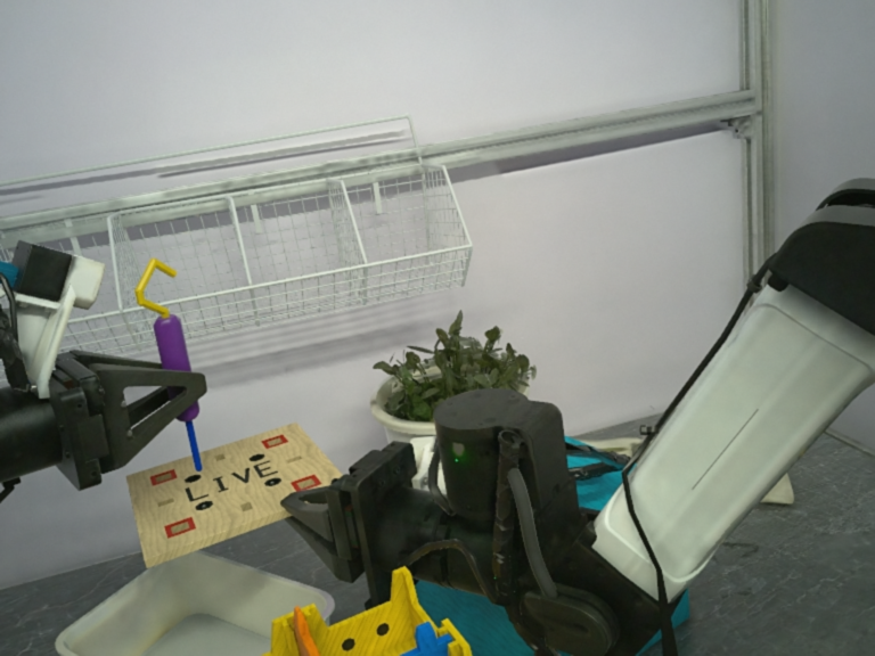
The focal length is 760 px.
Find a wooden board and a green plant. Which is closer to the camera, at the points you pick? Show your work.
Wooden board: at (270, 472), depth: about 61.6 cm
Green plant: at (407, 396), depth: about 74.9 cm
Depths: 61.6 < 74.9
Closer to the camera: wooden board
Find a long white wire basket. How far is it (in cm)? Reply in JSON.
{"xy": [120, 212], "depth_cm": 77.5}
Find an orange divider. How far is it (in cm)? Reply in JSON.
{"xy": [308, 641], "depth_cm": 40.4}
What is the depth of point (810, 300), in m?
0.29
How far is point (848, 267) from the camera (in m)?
0.27
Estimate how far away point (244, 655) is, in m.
0.67
